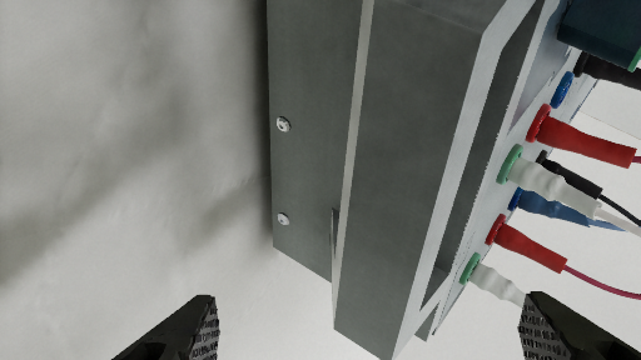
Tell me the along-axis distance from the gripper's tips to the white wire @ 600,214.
The white wire @ 600,214: 5.3 cm.
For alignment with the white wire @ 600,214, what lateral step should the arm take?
For the white wire @ 600,214: 6.9 cm right.
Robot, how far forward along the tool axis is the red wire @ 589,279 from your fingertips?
I'd say 8.5 cm.
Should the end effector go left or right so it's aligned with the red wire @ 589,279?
Right for the red wire @ 589,279.
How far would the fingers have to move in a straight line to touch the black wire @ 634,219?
18.0 cm from the fingertips.
